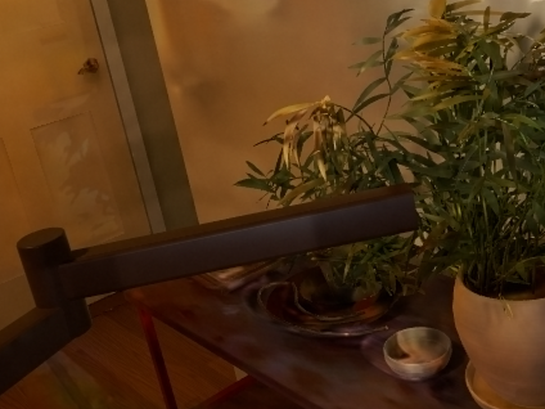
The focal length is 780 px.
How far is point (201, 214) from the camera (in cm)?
186.9
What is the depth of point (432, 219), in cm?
92.6
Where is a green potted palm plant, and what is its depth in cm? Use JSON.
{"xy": [523, 263], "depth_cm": 81.0}
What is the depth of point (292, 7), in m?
1.34
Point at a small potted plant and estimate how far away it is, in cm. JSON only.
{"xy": [319, 147], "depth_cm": 96.0}
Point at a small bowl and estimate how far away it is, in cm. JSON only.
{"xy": [415, 345], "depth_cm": 106.6}
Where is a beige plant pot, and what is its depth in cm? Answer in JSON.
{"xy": [530, 365], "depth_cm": 84.9}
